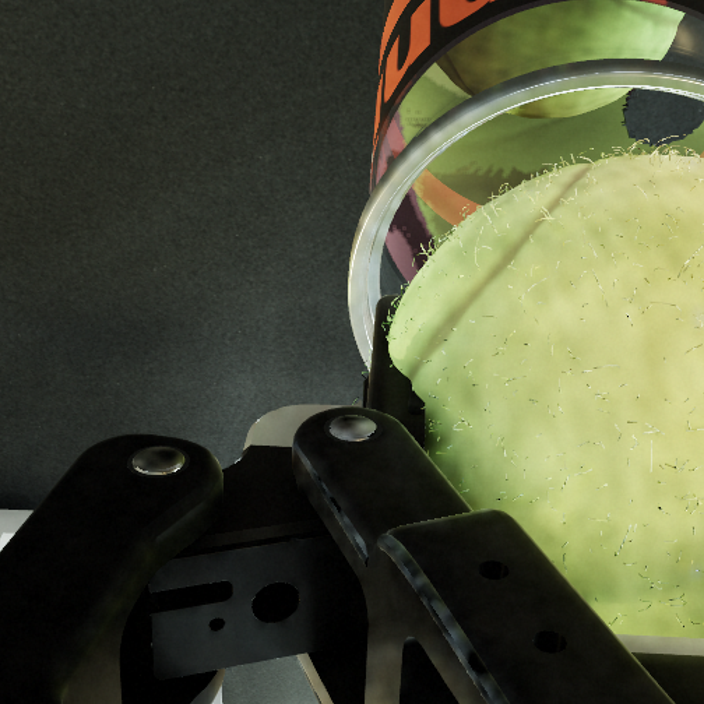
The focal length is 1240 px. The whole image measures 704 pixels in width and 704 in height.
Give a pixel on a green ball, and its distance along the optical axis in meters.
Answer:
[666, 394], 0.120 meters

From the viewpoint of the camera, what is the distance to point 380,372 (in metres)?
0.14

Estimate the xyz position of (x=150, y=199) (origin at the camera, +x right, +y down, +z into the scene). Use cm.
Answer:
(-7.1, -5.4, 43.8)

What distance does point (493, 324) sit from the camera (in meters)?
0.13

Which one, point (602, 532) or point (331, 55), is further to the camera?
point (331, 55)

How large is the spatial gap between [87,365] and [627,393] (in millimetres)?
391

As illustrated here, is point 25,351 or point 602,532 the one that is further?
point 25,351

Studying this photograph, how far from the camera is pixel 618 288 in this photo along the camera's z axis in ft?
0.41

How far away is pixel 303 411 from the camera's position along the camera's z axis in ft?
0.46

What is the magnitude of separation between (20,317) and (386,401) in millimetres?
365

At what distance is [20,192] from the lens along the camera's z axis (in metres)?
0.44

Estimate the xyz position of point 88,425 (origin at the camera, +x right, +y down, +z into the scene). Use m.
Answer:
(-0.107, 0.030, 0.512)

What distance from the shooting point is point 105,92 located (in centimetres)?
41.1

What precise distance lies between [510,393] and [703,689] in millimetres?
41

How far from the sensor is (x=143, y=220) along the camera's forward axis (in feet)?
1.46

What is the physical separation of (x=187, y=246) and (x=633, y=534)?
34.5 centimetres

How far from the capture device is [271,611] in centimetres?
12.2

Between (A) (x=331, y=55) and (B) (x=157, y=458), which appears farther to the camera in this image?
(A) (x=331, y=55)
